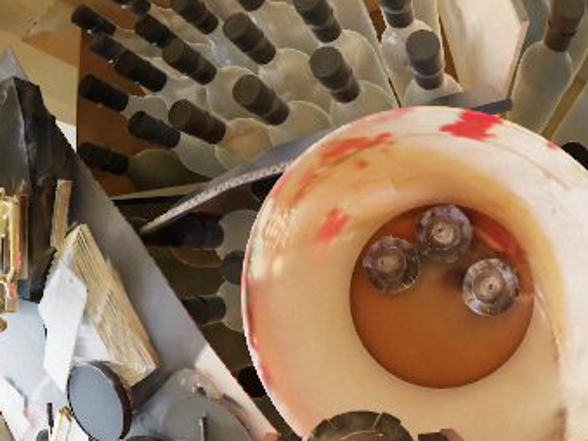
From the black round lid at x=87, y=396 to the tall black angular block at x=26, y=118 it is 10.3in.
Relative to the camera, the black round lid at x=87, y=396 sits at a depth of 13.1in.
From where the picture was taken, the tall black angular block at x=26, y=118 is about 13.8in away.
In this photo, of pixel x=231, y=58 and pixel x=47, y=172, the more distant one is pixel x=231, y=58.
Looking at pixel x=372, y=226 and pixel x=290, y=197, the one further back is pixel x=372, y=226.
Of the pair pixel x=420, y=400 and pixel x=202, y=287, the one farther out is pixel x=202, y=287.
